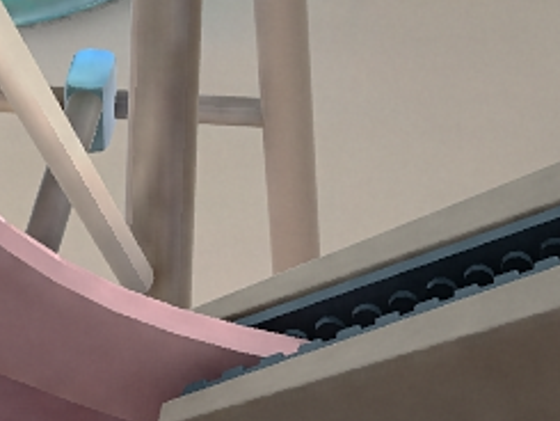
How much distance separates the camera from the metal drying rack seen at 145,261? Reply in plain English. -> The camera is 717 millimetres from the metal drying rack seen at 145,261.
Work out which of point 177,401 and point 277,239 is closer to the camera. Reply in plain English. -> Point 177,401 is the nearer one.
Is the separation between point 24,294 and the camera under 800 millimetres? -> Yes
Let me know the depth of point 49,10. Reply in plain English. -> 2036 millimetres.
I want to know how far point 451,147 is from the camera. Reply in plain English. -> Roughly 1934 millimetres.
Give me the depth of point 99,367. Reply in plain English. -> Looks like 365 millimetres.
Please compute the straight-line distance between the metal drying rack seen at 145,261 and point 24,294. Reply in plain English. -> That's roughly 355 millimetres.
